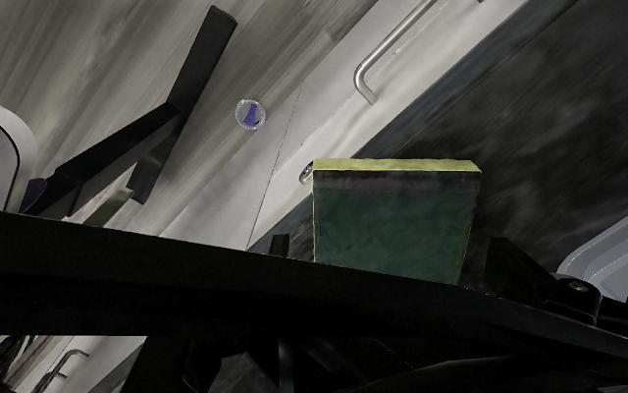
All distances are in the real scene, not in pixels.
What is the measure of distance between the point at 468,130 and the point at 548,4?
60 millimetres

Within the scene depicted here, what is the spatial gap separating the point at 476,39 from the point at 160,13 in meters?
0.963

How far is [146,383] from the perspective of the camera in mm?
76

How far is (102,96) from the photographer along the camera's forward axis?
105.6cm

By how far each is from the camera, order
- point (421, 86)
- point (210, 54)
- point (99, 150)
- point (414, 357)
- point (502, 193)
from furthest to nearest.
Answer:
point (210, 54)
point (99, 150)
point (421, 86)
point (502, 193)
point (414, 357)

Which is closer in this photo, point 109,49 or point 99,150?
point 99,150

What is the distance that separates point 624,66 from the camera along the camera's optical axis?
153mm

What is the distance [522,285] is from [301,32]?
0.948 m

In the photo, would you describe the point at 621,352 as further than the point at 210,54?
No

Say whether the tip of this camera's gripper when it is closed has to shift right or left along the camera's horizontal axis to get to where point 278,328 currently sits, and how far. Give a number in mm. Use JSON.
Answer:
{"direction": "left", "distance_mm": 35}

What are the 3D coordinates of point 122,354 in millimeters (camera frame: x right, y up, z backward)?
(-206, -169, -387)

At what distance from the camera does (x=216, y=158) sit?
3.724ft

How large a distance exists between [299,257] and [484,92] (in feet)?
0.418

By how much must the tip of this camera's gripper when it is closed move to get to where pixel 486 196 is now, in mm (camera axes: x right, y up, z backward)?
(56, 22, -14)

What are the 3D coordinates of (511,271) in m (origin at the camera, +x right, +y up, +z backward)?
(0.076, -0.029, -0.138)

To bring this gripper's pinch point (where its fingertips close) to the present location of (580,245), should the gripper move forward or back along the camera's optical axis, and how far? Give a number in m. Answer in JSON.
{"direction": "forward", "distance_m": 0.026}

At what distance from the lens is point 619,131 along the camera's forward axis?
0.546 ft

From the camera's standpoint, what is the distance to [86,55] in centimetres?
100.2

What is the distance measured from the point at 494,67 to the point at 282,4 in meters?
0.895

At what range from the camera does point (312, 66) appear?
99.1cm

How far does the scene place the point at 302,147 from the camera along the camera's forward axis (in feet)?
1.269

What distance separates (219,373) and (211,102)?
91.3 cm

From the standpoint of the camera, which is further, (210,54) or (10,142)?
(210,54)

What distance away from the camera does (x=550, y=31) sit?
5.84 inches

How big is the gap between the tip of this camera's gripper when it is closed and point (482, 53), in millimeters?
103

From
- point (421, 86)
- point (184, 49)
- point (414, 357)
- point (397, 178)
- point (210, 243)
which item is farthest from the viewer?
point (184, 49)

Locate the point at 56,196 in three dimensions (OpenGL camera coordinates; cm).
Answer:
(-37.1, 0.1, -51.9)
